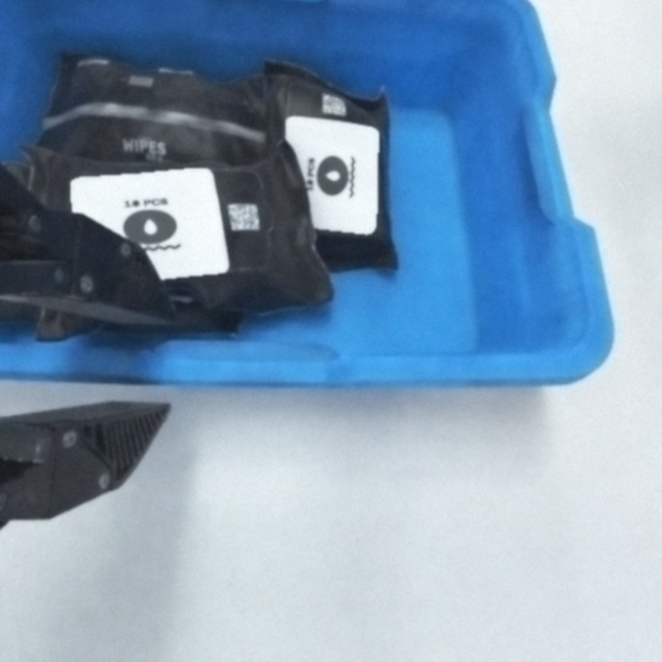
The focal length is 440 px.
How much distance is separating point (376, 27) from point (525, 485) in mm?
286

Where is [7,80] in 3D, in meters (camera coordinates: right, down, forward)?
(-0.181, -0.141, 0.237)

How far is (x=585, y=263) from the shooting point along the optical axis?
20.2cm

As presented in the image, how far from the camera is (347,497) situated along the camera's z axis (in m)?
0.237

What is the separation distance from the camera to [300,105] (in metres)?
0.250

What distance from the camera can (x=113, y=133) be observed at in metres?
0.245

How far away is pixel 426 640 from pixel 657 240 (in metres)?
0.295

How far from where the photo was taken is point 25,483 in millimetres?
105

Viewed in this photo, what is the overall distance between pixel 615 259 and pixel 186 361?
11.34 inches

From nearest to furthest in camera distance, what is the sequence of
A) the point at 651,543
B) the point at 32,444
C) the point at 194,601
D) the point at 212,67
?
the point at 32,444
the point at 194,601
the point at 651,543
the point at 212,67

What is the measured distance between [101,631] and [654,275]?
38.3 cm

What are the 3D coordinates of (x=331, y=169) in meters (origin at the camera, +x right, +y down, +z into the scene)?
(0.000, -0.094, 0.251)

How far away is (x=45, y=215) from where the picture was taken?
0.107 meters

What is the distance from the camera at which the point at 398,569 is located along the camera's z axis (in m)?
0.230

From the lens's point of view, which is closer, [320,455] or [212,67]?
[320,455]

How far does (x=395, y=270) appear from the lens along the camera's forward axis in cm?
26.4

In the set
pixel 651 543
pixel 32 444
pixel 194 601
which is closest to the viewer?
pixel 32 444

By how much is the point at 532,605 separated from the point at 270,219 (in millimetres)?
240

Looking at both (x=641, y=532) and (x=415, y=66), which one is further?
(x=415, y=66)

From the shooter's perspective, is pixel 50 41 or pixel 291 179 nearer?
pixel 291 179

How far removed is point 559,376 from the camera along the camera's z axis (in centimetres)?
18.5

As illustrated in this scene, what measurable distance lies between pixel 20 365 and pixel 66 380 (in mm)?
16

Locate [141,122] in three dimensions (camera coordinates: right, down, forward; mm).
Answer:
(-109, -121, 247)
